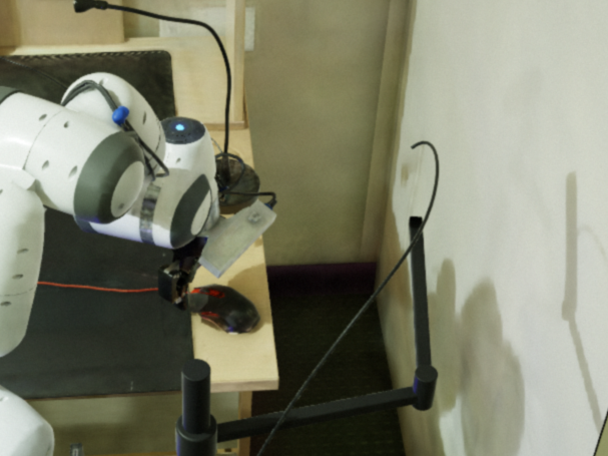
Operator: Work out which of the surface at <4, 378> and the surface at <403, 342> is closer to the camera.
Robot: I'd say the surface at <4, 378>.
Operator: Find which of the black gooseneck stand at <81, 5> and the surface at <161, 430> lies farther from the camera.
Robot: the surface at <161, 430>
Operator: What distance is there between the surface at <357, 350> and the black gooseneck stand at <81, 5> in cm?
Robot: Roughly 139 cm in a straight line.
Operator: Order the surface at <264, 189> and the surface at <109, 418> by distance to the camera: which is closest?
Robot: It looks like the surface at <109, 418> is nearer.
